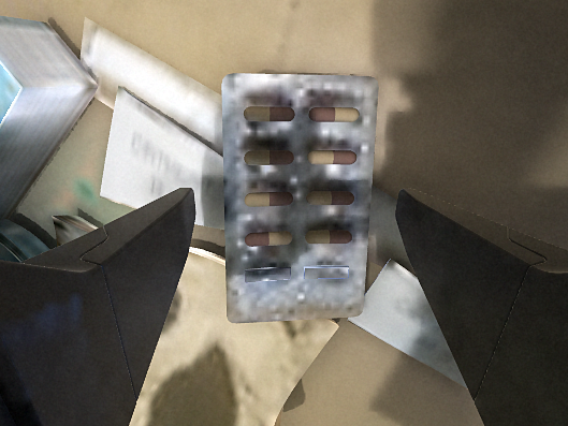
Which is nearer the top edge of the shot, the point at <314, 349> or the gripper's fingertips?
the gripper's fingertips
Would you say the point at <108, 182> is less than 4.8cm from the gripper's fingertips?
no
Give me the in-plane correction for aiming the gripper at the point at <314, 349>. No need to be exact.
1cm to the right; 8cm down
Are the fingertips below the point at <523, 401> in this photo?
no
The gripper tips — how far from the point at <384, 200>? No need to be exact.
5cm
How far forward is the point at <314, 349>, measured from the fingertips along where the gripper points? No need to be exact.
1cm
